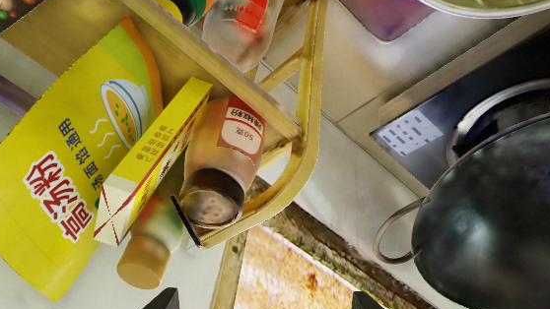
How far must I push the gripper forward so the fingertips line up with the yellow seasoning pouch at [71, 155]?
Roughly 17.2 cm ahead of the tips.
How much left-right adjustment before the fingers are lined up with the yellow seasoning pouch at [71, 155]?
About 12.8 cm to the left, I think.
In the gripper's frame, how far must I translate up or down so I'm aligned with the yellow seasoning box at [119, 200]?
The gripper should go 5.7 cm down.
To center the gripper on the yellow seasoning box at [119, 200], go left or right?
left
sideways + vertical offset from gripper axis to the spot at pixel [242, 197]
The gripper should go 1.4 cm to the left and 7.2 cm down.
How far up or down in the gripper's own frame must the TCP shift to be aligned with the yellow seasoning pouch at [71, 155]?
It's 3.5 cm down in the gripper's frame.
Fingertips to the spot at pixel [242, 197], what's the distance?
Around 20.1 cm to the spot at pixel [242, 197].
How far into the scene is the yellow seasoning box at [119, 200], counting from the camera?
I'd say 28.1 cm.
